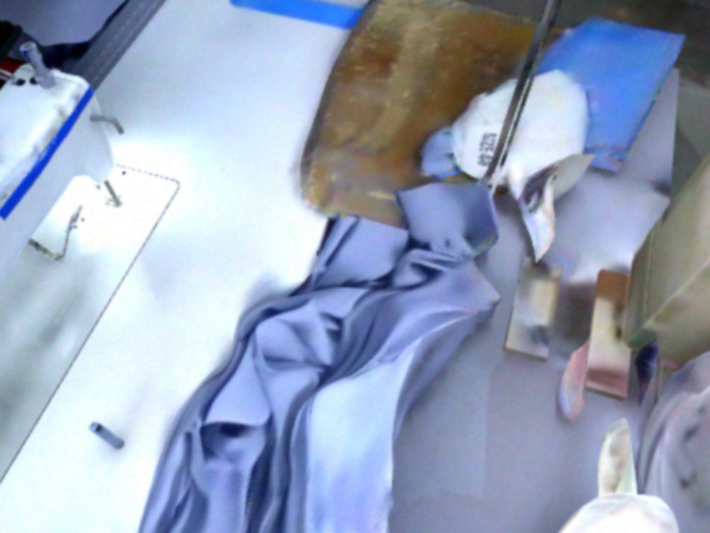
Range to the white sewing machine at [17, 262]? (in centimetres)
76.5 cm
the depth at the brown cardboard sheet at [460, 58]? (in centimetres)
95.7 cm
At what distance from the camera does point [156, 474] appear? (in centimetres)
62.1 cm
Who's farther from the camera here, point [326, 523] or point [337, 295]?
point [337, 295]
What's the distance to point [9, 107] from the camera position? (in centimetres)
61.0 cm
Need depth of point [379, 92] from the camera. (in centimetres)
90.7 cm
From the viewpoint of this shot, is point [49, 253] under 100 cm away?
yes
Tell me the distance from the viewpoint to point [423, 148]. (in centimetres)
85.1 cm
